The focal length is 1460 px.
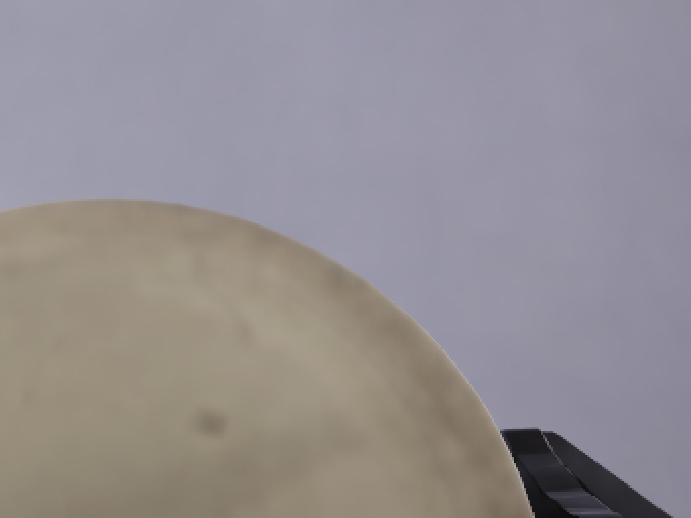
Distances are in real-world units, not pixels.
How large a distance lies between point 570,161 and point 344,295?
0.65 m

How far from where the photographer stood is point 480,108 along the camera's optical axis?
75.7 cm

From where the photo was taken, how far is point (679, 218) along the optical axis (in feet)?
2.44

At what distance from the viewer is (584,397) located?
28.42 inches

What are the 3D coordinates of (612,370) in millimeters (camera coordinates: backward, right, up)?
(-725, 130, -55)

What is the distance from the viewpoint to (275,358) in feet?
0.36

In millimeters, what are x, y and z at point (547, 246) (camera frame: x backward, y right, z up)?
(-740, 100, 6)

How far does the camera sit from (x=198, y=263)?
0.367 feet

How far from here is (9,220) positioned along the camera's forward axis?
0.374 ft

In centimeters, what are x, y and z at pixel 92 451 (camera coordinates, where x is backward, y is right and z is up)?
(-10.5, -1.8, -1.4)

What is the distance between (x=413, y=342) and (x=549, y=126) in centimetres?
65.5

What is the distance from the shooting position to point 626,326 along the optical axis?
0.73 m

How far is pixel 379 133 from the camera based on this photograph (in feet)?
2.47

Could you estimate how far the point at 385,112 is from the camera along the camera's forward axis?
0.76 meters
